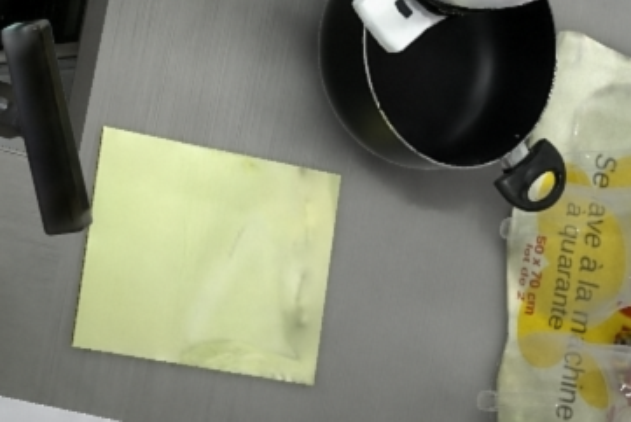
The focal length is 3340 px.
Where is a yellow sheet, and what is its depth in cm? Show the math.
Position in the image: (193, 235)
Opposite edges: (190, 365), (224, 151)
Span in the image = sqrt((224 - 190)^2 + (365 - 151)^2) = 217 px
Real span: about 21.1 cm
Depth = focal length * real span / span in the image = 3340 * 21.1 / 217 = 324.8 cm
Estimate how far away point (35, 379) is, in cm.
311.7
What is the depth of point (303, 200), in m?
3.31
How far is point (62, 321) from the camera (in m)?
3.14
